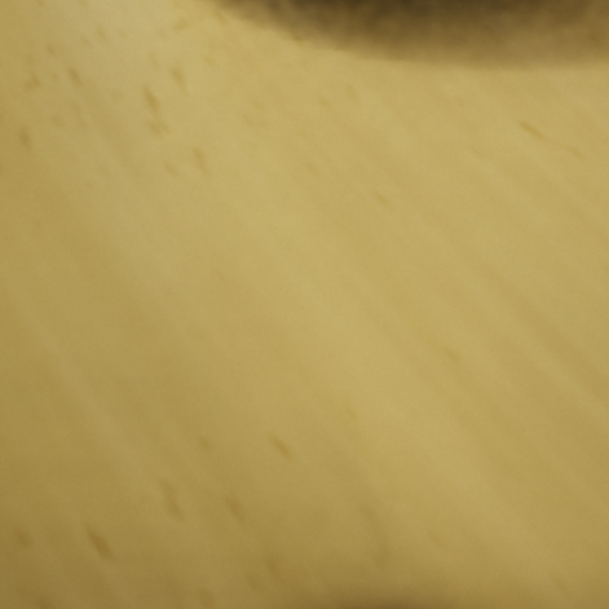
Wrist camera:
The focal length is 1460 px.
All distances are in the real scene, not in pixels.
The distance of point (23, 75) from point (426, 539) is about 0.133m.
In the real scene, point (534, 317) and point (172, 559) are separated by 0.072m, point to point.
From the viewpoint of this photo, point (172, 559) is 0.218m away.
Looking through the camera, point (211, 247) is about 0.258m away.
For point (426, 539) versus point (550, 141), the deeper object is point (550, 141).
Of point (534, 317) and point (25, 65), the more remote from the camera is point (25, 65).
